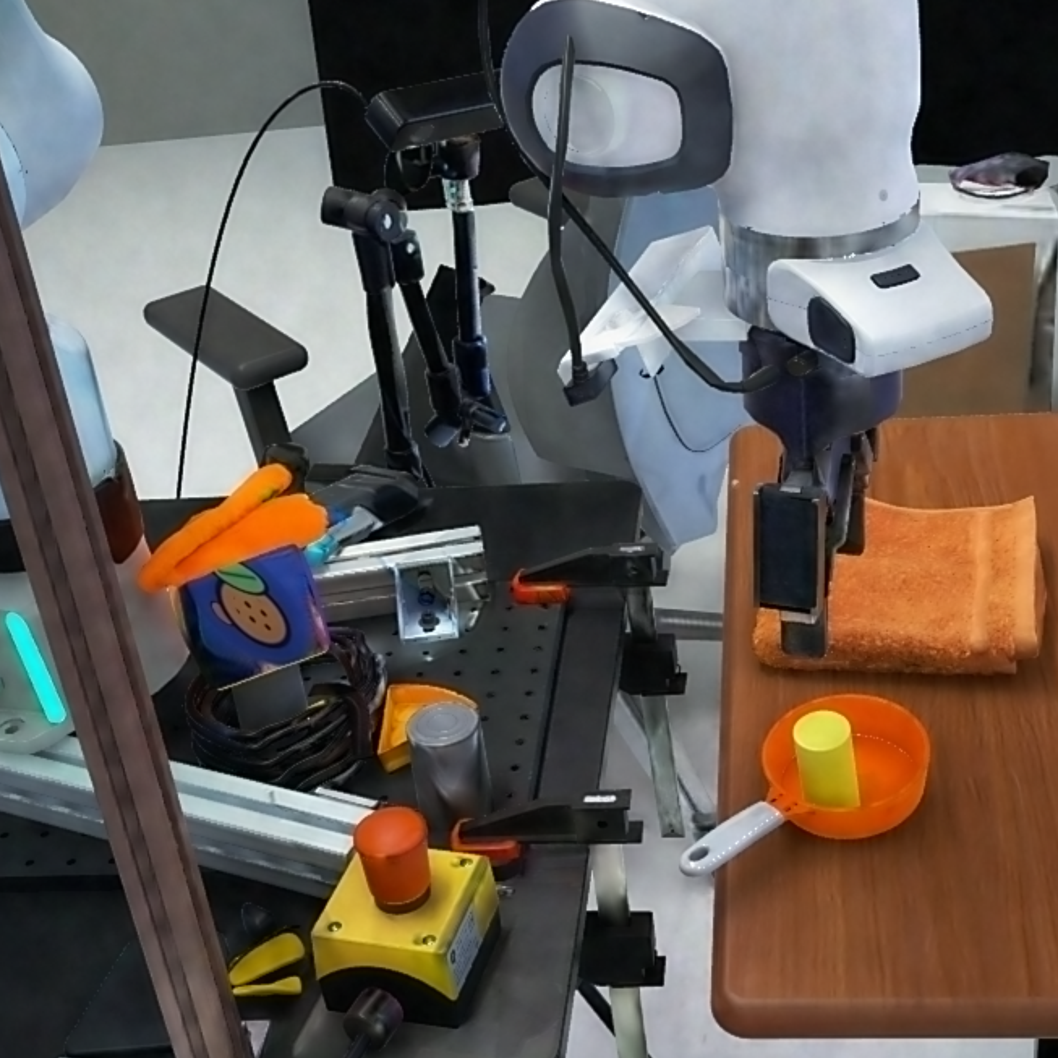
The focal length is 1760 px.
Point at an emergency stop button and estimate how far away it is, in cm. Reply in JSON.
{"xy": [386, 945], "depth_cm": 88.0}
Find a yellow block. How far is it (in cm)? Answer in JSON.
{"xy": [838, 780], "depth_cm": 90.9}
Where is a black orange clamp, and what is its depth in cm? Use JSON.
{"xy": [622, 566], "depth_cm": 120.1}
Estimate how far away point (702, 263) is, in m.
0.85
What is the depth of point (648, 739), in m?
1.28
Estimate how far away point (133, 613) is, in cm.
107.7
